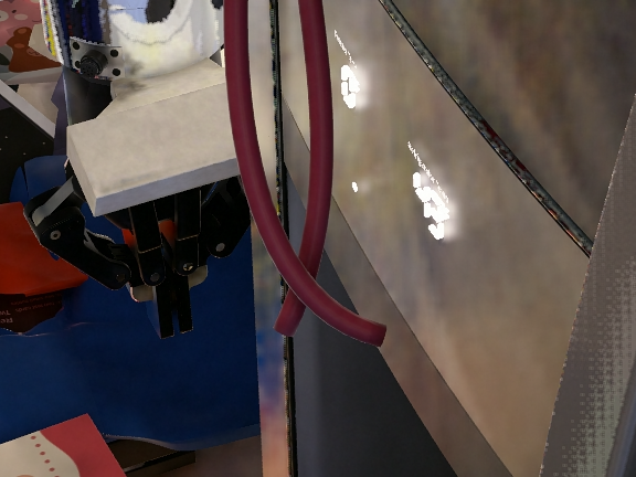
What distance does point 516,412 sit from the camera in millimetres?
769

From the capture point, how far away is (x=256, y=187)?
2.390 ft

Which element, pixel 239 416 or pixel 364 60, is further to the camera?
pixel 239 416

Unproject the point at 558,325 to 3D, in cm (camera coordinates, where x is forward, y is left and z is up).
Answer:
(72.2, -6.7, -2.4)

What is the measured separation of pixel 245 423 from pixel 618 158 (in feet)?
2.795

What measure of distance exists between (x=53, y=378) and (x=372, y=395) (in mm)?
415

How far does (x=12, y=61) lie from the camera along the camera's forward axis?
1.692 m

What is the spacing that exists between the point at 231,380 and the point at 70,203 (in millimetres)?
238

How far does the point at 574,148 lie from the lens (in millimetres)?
677

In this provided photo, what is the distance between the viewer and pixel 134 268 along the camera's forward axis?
1.272 meters

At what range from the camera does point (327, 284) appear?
1.016 m

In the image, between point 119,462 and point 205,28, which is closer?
point 205,28

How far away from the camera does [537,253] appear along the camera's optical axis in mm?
721

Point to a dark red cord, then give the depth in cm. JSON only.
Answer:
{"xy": [233, 19], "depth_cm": 71.8}

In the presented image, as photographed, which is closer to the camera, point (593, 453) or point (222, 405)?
point (593, 453)

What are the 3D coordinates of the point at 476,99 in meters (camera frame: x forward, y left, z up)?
(0.730, -0.045, 0.039)

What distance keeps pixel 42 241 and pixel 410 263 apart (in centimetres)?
43.7

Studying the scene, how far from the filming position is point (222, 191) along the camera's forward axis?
4.211 feet
